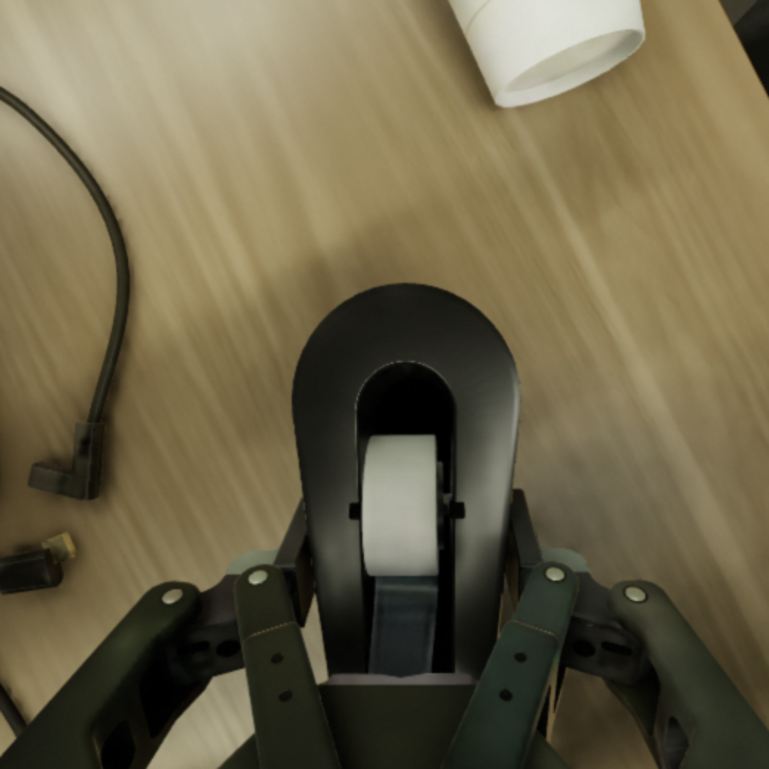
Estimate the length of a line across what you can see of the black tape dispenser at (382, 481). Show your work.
True span: about 6.0 cm
Opposite edges: (300, 478), (514, 486)
Span in pixels = sqrt((514 - 300)^2 + (486 - 478)^2) = 214 px
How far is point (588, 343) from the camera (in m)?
0.245
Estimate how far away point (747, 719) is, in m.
0.100
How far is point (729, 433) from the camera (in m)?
0.247
